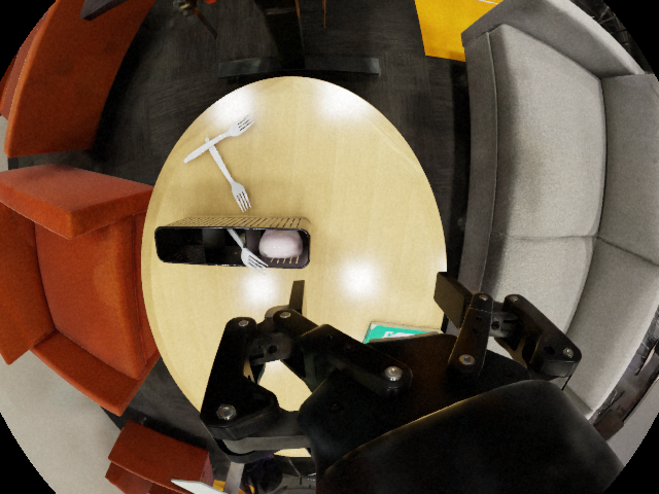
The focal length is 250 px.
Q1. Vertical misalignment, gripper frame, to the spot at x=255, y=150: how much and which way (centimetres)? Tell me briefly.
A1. Offset is 11.0 cm up.

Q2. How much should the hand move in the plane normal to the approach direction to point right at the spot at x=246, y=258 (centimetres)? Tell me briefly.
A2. It's 14.1 cm left and 5.3 cm down.

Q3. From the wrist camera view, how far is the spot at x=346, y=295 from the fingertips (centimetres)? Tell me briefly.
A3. Estimated at 36.0 cm.

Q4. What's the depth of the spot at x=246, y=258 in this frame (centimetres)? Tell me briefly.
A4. 36.2 cm.

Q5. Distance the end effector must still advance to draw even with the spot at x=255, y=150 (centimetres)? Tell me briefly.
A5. I'd say 30.6 cm.

